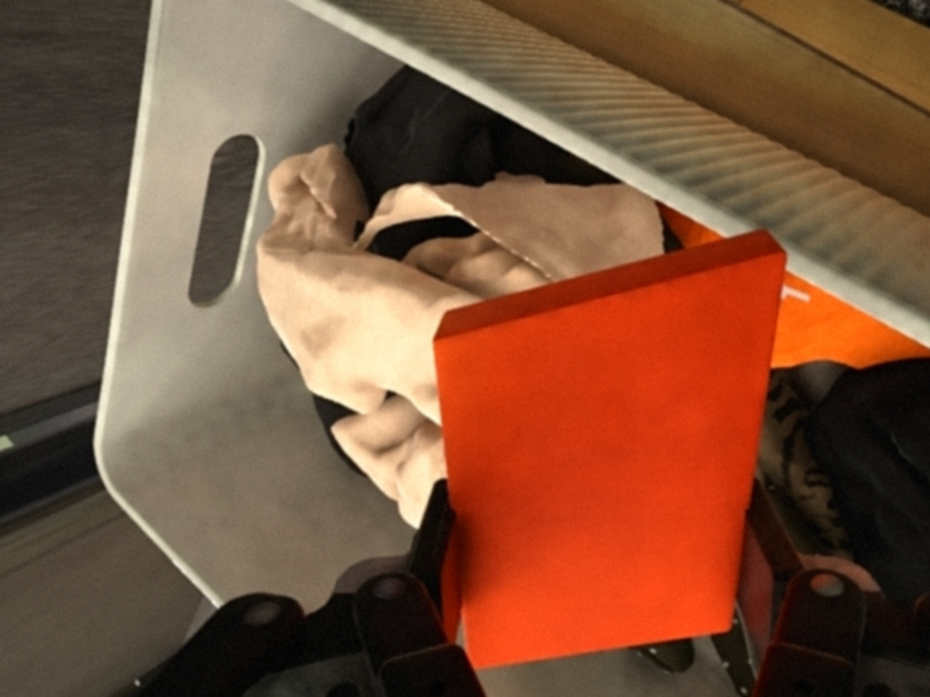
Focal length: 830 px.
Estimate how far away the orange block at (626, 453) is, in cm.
17.2
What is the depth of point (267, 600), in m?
0.131
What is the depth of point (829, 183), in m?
0.327
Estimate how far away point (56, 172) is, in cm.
66.8
